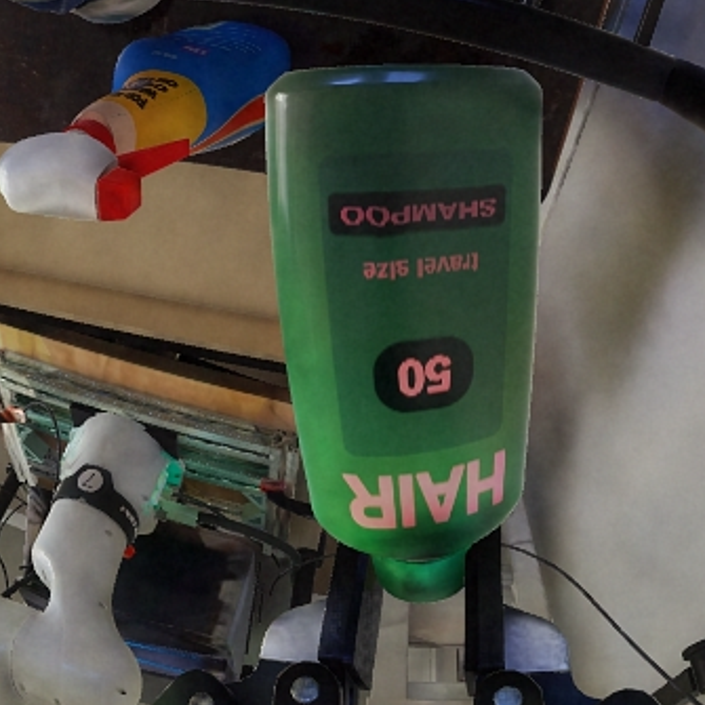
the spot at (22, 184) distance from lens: 20.8 cm
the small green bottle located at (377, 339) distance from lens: 7.7 cm
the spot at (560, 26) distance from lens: 10.6 cm
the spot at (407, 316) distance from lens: 7.6 cm
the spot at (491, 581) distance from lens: 9.7 cm
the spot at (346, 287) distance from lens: 7.4 cm
